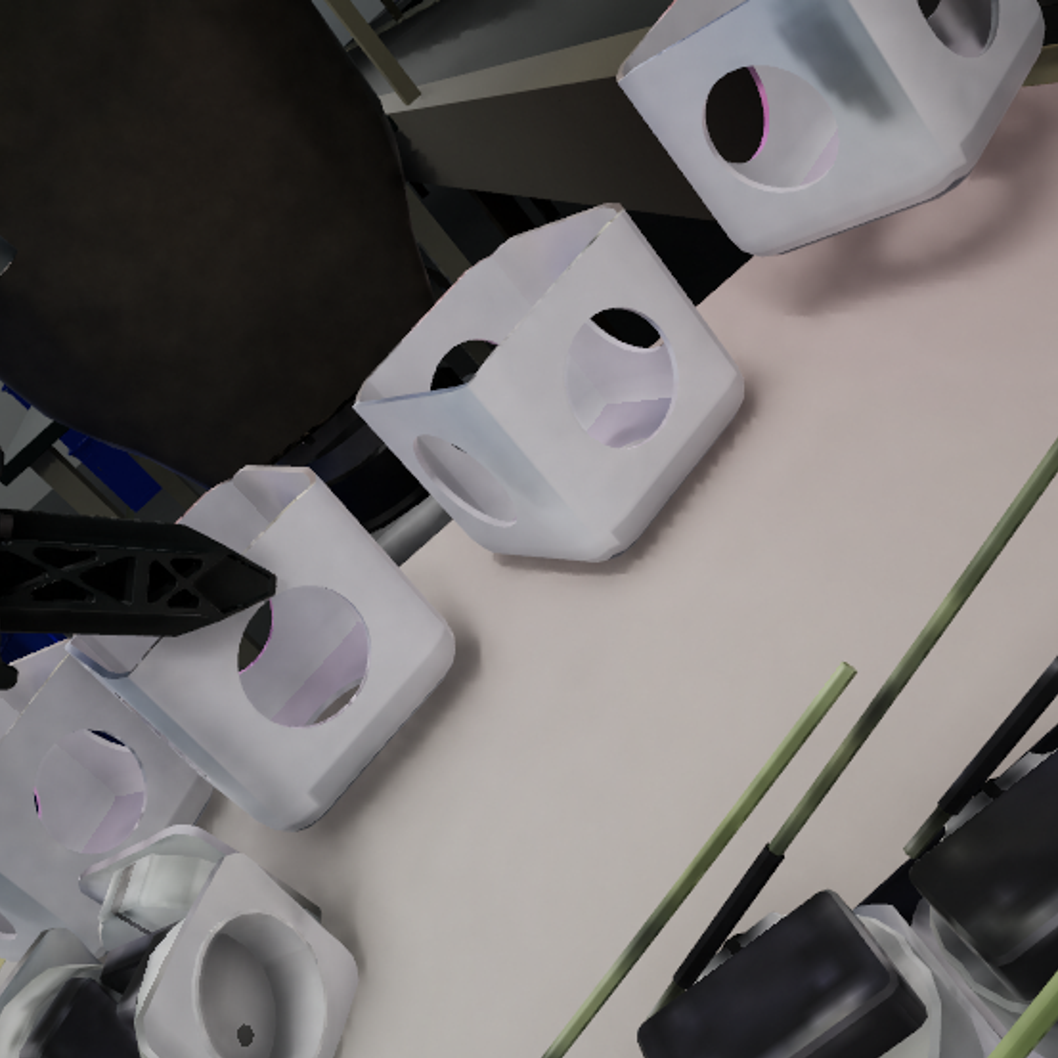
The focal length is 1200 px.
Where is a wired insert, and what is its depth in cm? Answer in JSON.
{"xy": [727, 1034], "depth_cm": 17.2}
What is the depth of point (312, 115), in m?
0.448
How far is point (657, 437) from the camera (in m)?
0.343
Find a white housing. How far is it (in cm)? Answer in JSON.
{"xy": [335, 615], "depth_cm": 41.7}
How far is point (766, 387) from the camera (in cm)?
37.2
